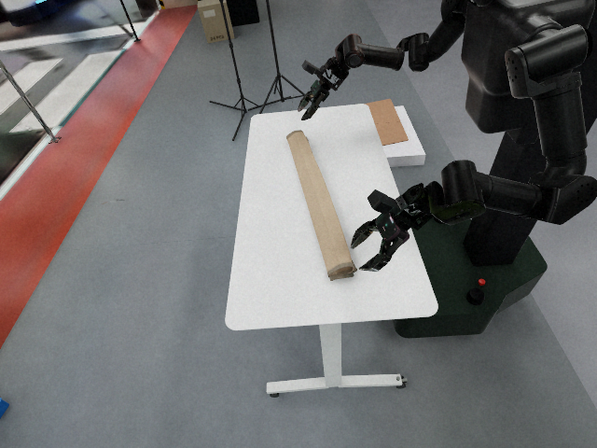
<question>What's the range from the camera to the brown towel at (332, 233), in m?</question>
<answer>1.14 metres</answer>
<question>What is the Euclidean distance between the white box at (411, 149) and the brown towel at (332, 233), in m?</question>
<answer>1.70 metres</answer>
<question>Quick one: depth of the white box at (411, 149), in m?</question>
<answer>2.56 metres</answer>
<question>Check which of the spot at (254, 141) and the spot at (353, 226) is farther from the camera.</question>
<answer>The spot at (254, 141)</answer>
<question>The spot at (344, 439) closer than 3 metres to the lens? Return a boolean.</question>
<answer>True</answer>
